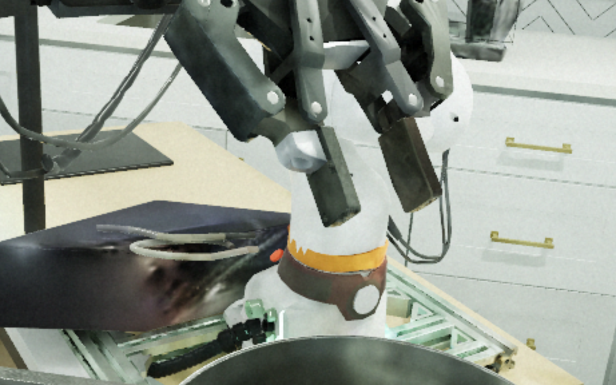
Operator: what is distance between the spot at [140, 145] and the spot at [492, 273]
Measure in metres. Return JSON.
Robot: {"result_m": 0.89}
Operator: Let me know the depth of the spot at [136, 270]. Measure in metres. Return JSON.
Robot: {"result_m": 0.99}
Operator: Straight-line distance, the spot at [429, 340] to the spot at [489, 377], in metres? Return JSON.
Robot: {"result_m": 0.69}
Operator: How far away from the viewer does the spot at [140, 145] sit, in metres? Return JSON.
Robot: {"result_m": 1.77}
Operator: Hey, which is nearer the camera, the spot at [193, 112] or the spot at [429, 340]? Return JSON.
Robot: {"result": "spot at [429, 340]"}
